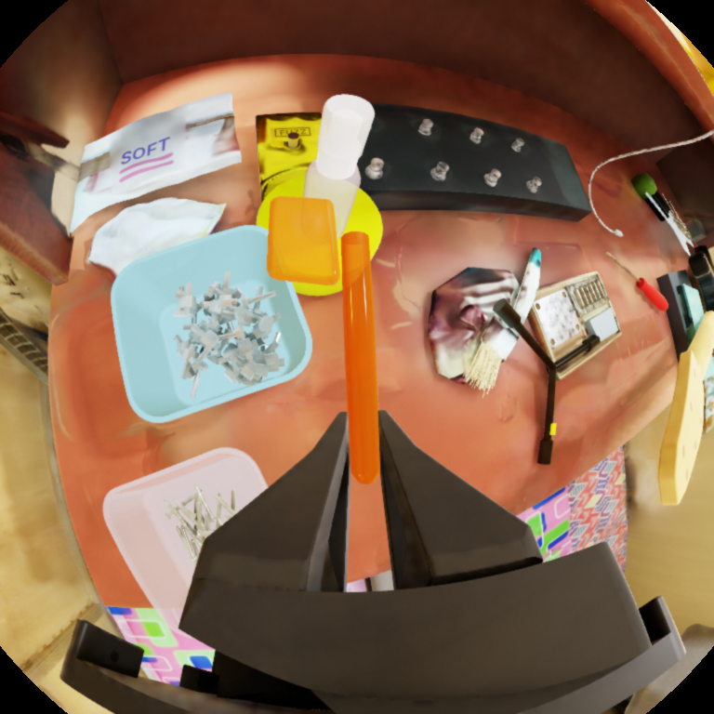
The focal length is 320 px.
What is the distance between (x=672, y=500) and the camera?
0.118m

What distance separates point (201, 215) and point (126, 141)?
0.133 meters

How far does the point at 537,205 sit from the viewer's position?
11.41 inches

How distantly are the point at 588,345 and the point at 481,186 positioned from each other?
19.9 centimetres

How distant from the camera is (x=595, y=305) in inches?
11.68

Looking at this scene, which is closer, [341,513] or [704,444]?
[341,513]

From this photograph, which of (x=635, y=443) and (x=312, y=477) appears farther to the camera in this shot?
(x=635, y=443)

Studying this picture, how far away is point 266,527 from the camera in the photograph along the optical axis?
1.86 inches

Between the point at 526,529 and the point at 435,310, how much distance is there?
8.68 inches

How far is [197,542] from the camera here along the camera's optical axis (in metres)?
0.174

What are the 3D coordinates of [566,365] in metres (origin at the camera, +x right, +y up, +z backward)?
(0.213, -0.009, -0.273)

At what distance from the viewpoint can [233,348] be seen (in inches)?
8.04

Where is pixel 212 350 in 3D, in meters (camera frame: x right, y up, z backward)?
(-0.097, 0.005, -0.198)

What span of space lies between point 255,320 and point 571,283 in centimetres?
33.2

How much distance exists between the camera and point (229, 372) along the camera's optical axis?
19.9cm

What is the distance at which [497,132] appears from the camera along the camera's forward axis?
273mm

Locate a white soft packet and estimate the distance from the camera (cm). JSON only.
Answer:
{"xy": [207, 124], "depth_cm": 21.0}

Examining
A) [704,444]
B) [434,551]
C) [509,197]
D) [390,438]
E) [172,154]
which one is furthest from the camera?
[704,444]

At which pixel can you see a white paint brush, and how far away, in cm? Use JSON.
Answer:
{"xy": [497, 352], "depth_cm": 24.2}
